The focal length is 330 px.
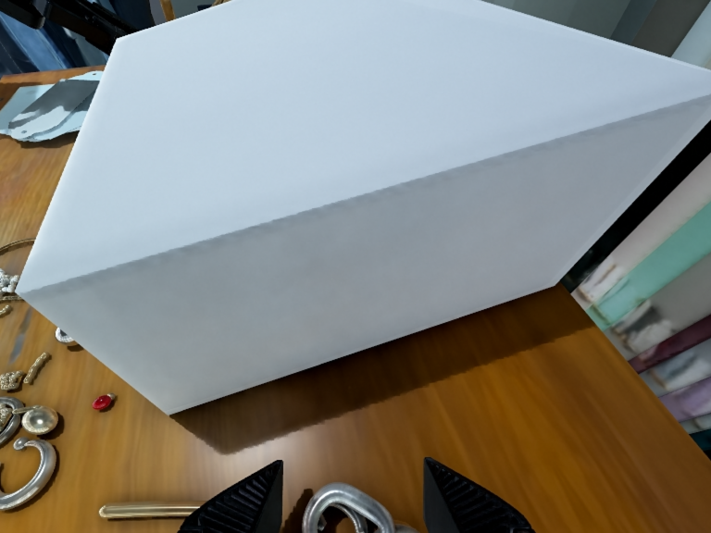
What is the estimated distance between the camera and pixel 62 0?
1.055 feet

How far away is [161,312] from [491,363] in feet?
0.638

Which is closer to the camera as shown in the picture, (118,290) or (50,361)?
(118,290)

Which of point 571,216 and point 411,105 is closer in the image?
point 411,105

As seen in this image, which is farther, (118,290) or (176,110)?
(176,110)

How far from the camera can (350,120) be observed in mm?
141

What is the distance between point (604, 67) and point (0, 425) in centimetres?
36.8

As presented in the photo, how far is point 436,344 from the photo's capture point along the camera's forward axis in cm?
22.6

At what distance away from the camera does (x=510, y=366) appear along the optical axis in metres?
0.218

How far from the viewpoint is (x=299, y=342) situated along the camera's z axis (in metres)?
0.180

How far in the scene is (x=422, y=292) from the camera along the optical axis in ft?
0.613

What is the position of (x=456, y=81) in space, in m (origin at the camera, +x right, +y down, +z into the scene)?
(0.047, -0.087, 0.157)

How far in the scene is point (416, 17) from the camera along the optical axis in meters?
0.215

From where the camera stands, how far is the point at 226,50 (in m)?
0.198

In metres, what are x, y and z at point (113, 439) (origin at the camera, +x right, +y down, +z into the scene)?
(-0.139, 0.099, 0.184)

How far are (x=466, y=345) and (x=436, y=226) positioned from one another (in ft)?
0.384

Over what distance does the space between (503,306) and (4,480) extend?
31.7 centimetres

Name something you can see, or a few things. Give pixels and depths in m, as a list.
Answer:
- white box (391, 178): 0.116 m
- white tag (37, 119): 0.363 m
